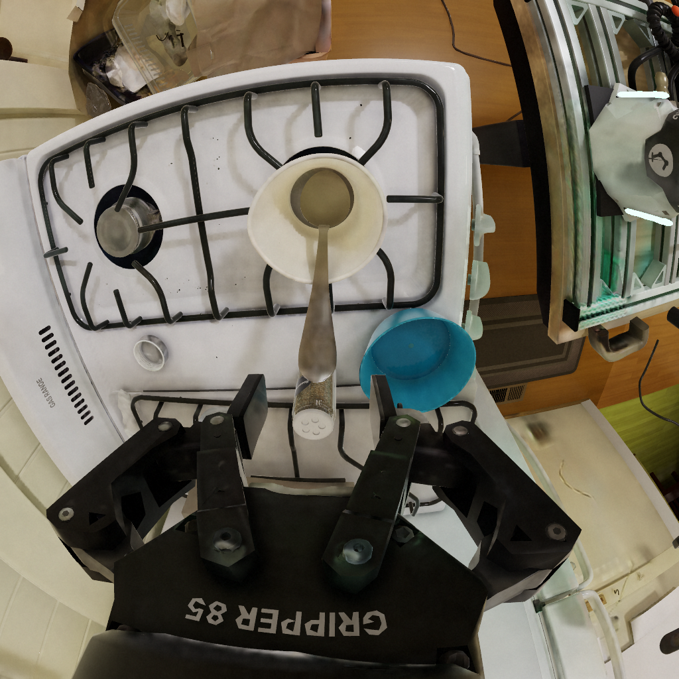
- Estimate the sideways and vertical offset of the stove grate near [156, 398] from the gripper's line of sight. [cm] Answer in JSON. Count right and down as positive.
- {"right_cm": -22.3, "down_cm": 12.6}
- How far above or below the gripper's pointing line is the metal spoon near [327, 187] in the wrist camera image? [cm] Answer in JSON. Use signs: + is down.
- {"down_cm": -10.7}
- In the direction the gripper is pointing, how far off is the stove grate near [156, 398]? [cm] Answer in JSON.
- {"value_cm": 18.9}
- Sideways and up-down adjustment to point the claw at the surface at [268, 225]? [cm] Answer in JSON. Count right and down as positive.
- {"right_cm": -4.2, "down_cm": -7.4}
